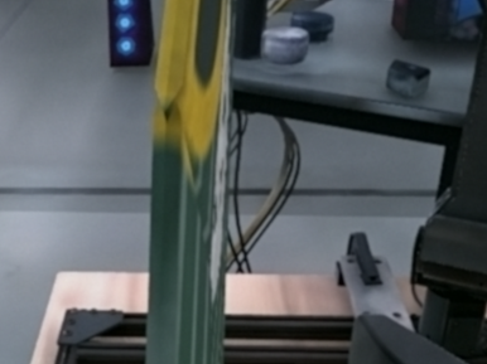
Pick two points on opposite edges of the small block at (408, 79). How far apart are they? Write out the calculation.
Actual span ≈ 5.4 cm
Opposite edges: (387, 74), (428, 85)
Apparent span = √((428 − 387)² + (85 − 74)²) = 42 px
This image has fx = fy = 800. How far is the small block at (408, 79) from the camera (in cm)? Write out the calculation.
Distance from the camera = focal length × actual span ÷ apparent span = 800 × 5.4 ÷ 42 = 102.9 cm
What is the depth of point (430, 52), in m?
1.202
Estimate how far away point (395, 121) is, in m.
1.039
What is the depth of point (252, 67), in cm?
115.1
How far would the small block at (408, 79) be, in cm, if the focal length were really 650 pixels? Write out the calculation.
Distance from the camera = focal length × actual span ÷ apparent span = 650 × 5.4 ÷ 42 = 83.6 cm
